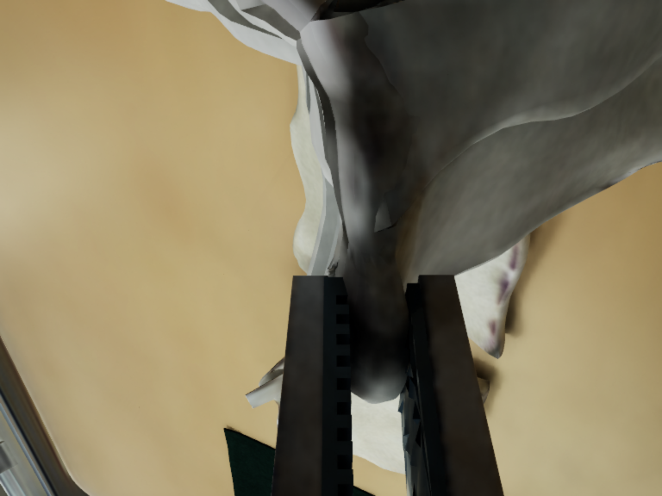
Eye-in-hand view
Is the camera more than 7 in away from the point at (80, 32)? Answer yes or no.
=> Yes.
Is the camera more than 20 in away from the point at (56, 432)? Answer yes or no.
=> Yes.
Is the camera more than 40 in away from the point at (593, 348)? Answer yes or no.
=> No.
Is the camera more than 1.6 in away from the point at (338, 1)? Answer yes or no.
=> Yes.
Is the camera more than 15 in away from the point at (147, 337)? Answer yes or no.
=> Yes.
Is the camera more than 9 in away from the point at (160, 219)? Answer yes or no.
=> Yes.
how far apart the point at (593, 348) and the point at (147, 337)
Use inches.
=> 16.3 in.
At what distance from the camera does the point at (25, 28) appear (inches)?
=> 18.0 in.
